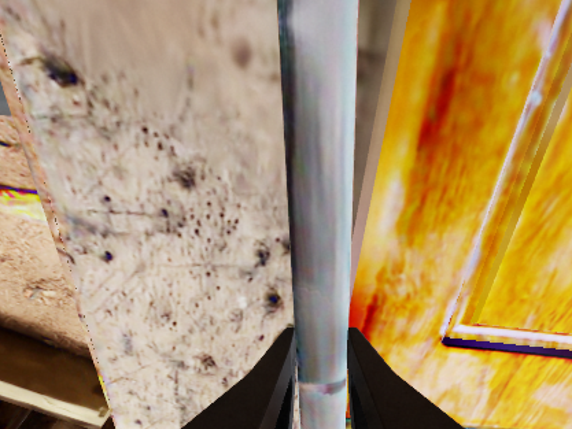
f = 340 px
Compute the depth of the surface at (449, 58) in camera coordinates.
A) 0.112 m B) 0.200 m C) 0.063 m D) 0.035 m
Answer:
A)
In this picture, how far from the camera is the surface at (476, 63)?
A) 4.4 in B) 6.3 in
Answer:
A)
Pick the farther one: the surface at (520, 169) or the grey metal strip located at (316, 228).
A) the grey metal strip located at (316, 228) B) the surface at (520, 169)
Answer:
B)
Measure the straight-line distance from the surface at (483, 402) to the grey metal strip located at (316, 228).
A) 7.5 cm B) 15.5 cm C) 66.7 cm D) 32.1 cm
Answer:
B)
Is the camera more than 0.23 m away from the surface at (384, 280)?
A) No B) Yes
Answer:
A)
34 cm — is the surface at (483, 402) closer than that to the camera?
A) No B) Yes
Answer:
B)
